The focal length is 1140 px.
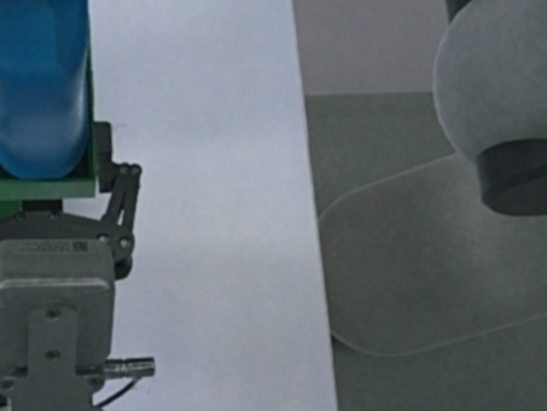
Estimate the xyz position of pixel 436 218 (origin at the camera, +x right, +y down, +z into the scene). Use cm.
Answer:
(14.9, 1.2, 104.7)

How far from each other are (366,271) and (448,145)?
0.299 meters

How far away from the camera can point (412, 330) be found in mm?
1101

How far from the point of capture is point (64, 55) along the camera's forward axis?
49.2 cm

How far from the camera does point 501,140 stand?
69.2 centimetres

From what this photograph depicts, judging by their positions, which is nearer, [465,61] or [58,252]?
[58,252]

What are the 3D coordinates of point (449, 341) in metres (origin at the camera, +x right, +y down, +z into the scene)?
(0.174, 0.134, 1.124)

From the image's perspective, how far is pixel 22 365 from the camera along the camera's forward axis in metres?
0.403

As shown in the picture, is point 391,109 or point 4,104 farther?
point 391,109

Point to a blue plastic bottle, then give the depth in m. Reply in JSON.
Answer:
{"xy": [50, 45], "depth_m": 0.492}

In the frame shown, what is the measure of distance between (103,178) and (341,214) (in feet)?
1.949

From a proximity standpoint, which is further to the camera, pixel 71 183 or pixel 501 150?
pixel 501 150

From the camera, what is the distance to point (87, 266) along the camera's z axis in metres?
0.390

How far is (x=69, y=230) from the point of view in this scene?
21.27 inches

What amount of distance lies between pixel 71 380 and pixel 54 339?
22 mm

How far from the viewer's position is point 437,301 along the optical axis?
106.3 cm

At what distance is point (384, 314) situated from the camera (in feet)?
3.603

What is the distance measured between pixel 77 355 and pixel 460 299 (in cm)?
69.0
